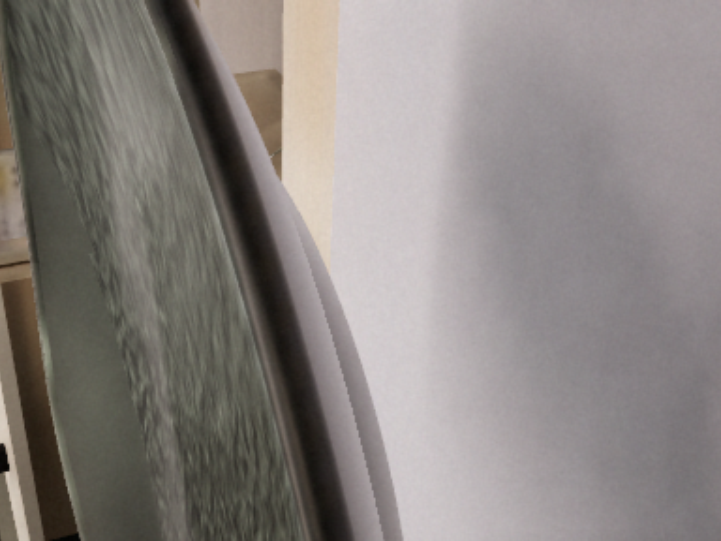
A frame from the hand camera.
What's the z-distance of the point at [344, 72] from the camera? [centimeters] Digits only.
=> 31.2
What's the z-distance of the point at [295, 130] from the camera? [centimeters] Digits only.
=> 42.0
Need to know the nearer one: the point at [378, 254] or the point at [87, 372].
=> point at [87, 372]
Taking 10 cm as the threshold, is the point at [605, 136] beyond it from the camera? True or false?
=> True
